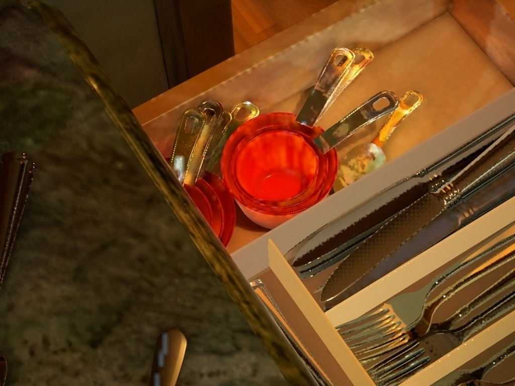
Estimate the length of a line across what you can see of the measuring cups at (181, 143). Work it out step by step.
True span: about 1.7 cm
Endpoints: (174, 141), (195, 149)
Span in pixels = sqrt((195 - 174)^2 + (149 - 141)^2) = 22 px
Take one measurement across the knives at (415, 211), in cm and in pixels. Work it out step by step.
True span: about 1.9 cm
Endpoints: (410, 204), (426, 224)
Span in pixels = sqrt((426 - 410)^2 + (224 - 204)^2) = 26 px
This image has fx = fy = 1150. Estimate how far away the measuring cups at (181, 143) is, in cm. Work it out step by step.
Distance = focal length * true span / span in pixels = 1150 * 1.7 / 22 = 88.9 cm
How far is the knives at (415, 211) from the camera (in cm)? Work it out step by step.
Distance = focal length * true span / span in pixels = 1150 * 1.9 / 26 = 84.0 cm
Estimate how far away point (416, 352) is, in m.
0.810
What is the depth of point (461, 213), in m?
0.847
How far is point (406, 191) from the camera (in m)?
0.861
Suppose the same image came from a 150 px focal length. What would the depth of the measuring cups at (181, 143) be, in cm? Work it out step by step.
Distance = focal length * true span / span in pixels = 150 * 1.7 / 22 = 11.6 cm
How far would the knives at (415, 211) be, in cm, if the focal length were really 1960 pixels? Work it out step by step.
Distance = focal length * true span / span in pixels = 1960 * 1.9 / 26 = 143.2 cm
